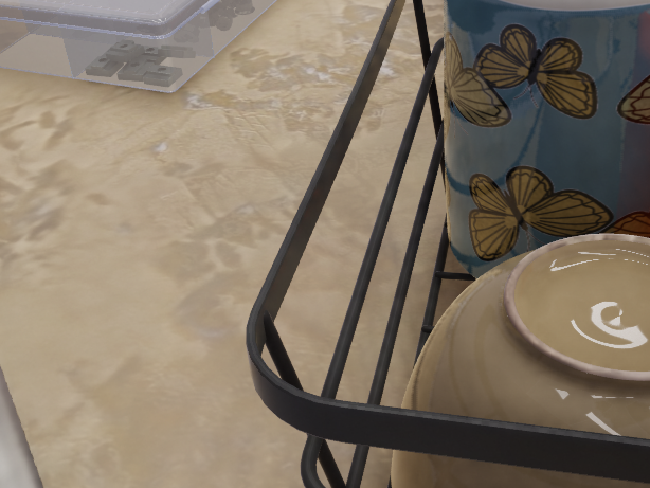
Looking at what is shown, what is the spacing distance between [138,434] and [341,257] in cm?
11.6

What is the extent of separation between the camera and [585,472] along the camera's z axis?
0.177 meters

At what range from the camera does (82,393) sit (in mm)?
359

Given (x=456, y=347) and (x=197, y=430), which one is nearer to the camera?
(x=456, y=347)

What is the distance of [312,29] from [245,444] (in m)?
0.327

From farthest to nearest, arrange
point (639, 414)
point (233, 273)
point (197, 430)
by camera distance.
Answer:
point (233, 273), point (197, 430), point (639, 414)

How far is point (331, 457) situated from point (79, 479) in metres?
0.121

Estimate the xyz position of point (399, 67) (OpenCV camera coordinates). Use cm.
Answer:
(4.1, -9.6, 54.8)

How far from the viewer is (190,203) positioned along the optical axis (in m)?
0.453

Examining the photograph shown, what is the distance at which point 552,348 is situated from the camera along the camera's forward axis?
8.98 inches

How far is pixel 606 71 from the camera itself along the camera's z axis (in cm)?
28.2

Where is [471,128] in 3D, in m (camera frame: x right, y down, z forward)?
(0.046, -0.036, 0.316)

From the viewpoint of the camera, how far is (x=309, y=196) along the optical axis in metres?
0.239

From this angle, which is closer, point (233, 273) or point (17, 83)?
point (233, 273)

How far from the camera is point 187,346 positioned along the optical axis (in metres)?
0.375

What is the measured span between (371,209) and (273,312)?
228 mm

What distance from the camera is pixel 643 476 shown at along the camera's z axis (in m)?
0.174
